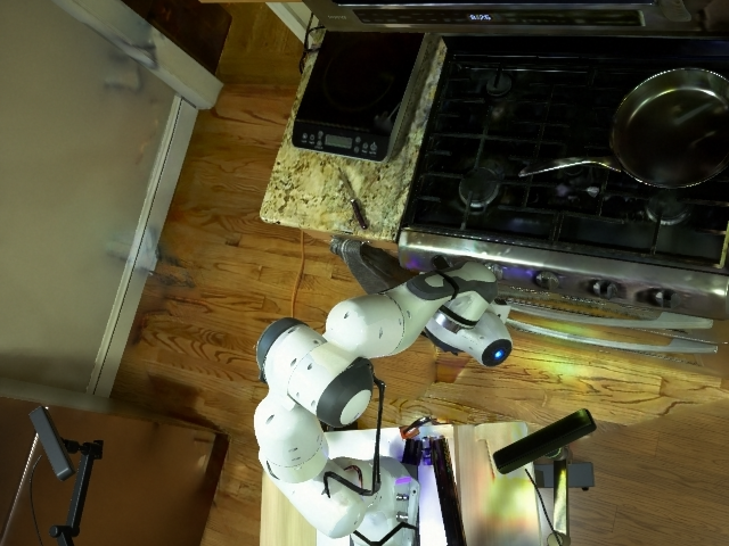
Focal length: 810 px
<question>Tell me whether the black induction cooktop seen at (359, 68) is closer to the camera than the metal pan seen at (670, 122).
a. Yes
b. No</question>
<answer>b</answer>
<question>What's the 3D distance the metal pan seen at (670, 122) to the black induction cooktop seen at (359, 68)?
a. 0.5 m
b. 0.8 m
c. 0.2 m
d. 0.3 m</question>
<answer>b</answer>
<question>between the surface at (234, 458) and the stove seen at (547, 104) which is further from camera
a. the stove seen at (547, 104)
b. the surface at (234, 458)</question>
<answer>b</answer>
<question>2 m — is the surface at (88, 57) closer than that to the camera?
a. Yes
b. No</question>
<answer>b</answer>
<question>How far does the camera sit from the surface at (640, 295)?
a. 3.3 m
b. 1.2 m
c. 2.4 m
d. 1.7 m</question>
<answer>d</answer>
